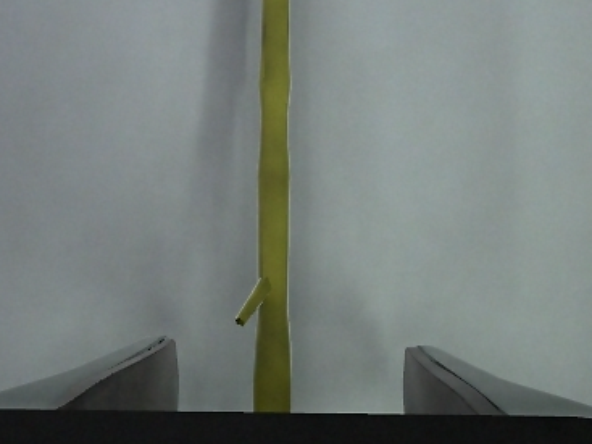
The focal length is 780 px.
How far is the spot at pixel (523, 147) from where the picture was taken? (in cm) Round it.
~16 cm
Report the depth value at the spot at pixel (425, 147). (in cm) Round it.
~16 cm
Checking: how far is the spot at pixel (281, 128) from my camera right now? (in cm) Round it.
~14 cm
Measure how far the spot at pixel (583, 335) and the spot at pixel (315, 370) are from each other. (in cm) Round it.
~5 cm
